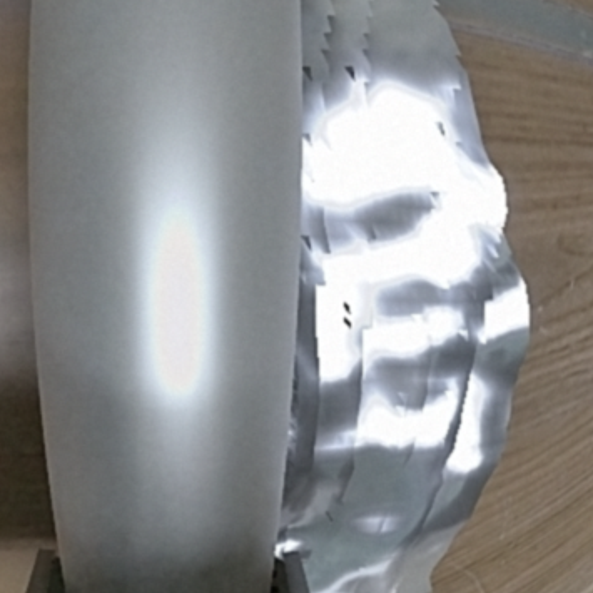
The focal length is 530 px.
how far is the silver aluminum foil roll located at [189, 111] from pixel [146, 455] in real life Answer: Roughly 4.5cm.
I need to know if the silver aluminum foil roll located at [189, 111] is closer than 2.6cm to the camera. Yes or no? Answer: no
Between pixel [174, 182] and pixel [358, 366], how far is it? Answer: Just about 7.8cm.
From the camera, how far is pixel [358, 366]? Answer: Its depth is about 12.4cm.
